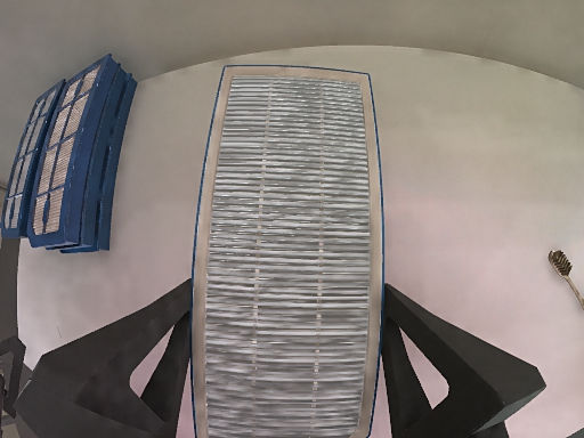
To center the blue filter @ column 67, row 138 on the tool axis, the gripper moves eight inches to the left and three inches up.
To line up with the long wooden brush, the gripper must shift right.
